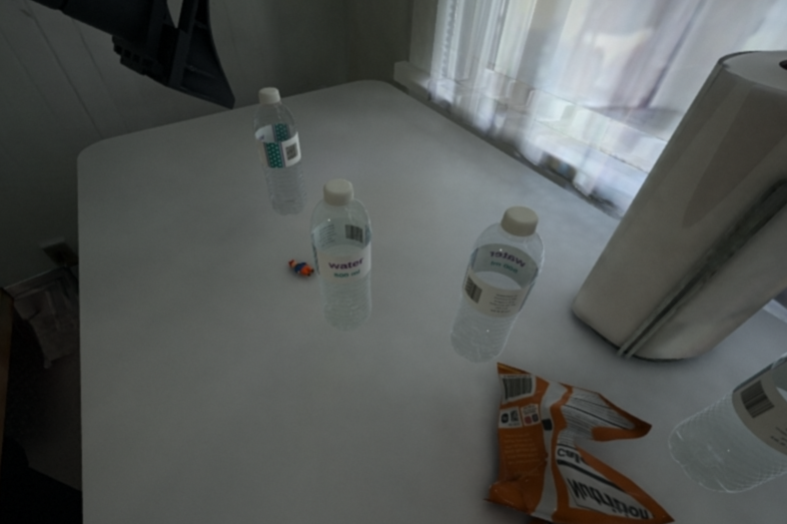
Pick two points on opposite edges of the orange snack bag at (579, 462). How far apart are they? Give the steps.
Physical span: about 12.2 cm
Edges: (561, 523), (600, 394)
Span in pixels = sqrt((600 - 561)^2 + (523 - 394)^2) = 135 px
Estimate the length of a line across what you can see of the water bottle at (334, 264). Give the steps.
Physical span: about 6.0 cm
Edges: (315, 267), (371, 261)
Span in pixels = sqrt((371 - 315)^2 + (267 - 261)^2) = 56 px
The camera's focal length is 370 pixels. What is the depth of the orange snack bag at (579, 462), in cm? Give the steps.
Distance = focal length * physical span / span in pixels = 370 * 12.2 / 135 = 33.4 cm
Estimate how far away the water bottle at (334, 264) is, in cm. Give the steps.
Distance = focal length * physical span / span in pixels = 370 * 6.0 / 56 = 39.6 cm
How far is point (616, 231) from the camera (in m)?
0.397
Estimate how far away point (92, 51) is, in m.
1.018
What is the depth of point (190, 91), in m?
0.362
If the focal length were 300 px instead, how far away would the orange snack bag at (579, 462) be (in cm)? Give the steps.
Distance = focal length * physical span / span in pixels = 300 * 12.2 / 135 = 27.1 cm
